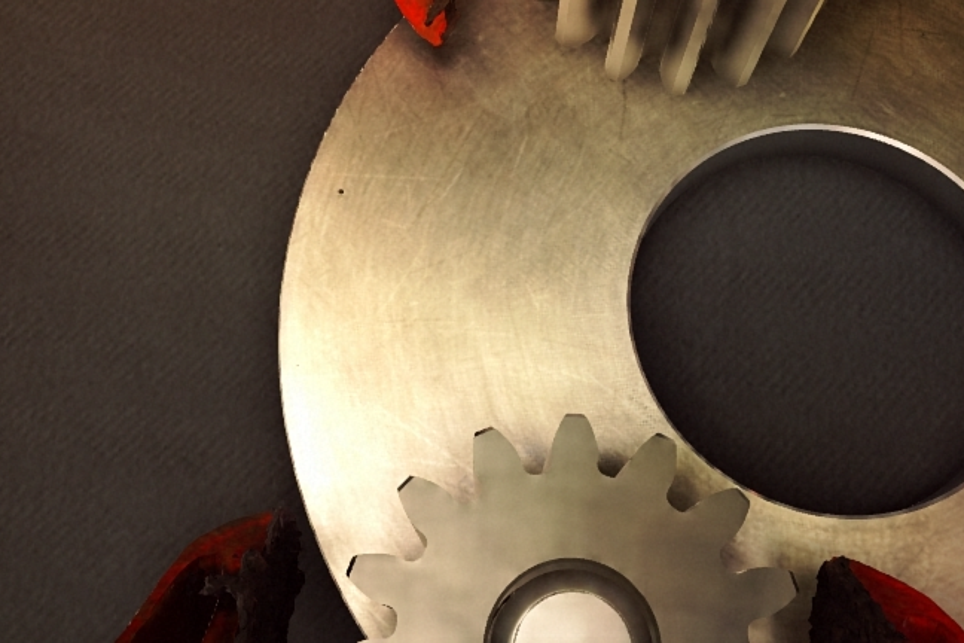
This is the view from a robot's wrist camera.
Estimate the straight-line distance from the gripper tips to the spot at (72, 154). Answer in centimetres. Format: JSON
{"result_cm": 9.0}
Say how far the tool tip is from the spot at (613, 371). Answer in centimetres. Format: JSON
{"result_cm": 3.1}
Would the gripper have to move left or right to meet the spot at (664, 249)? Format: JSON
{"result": "right"}
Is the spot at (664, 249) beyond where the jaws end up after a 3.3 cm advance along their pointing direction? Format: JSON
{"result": true}
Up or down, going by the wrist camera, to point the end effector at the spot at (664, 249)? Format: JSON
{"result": "up"}
